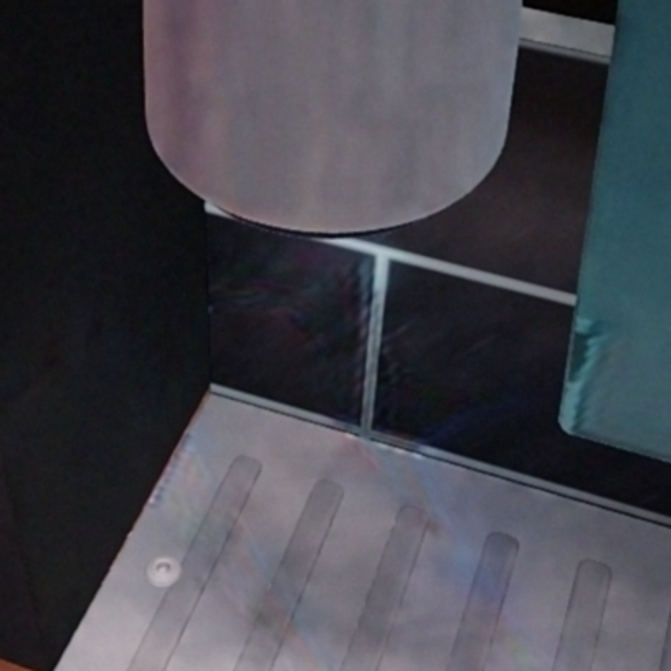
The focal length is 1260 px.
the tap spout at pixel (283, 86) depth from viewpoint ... 103 millimeters.
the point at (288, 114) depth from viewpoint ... 104 millimeters.
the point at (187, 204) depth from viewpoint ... 230 millimeters.
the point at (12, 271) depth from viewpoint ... 168 millimeters.
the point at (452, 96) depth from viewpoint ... 107 millimeters.
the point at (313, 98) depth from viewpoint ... 103 millimeters.
